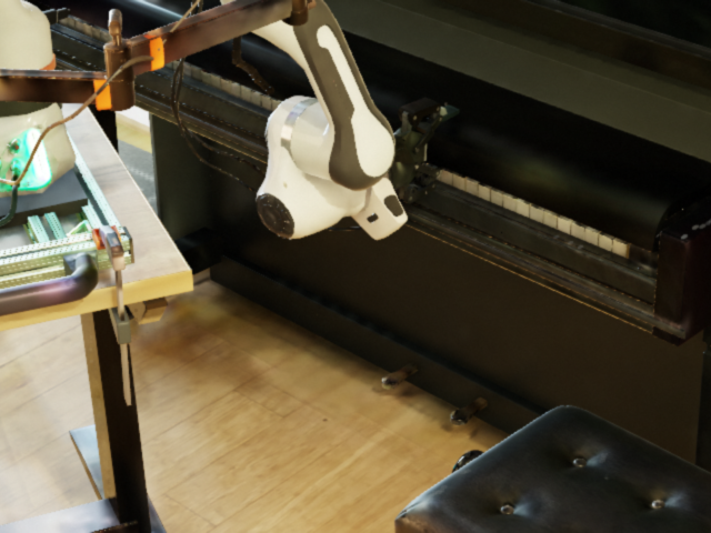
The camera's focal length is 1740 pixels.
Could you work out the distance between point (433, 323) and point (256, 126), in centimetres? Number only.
69

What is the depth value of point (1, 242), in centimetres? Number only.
237

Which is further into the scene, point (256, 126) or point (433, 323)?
point (433, 323)

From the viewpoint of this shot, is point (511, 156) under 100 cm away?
no

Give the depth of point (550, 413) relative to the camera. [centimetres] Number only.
244

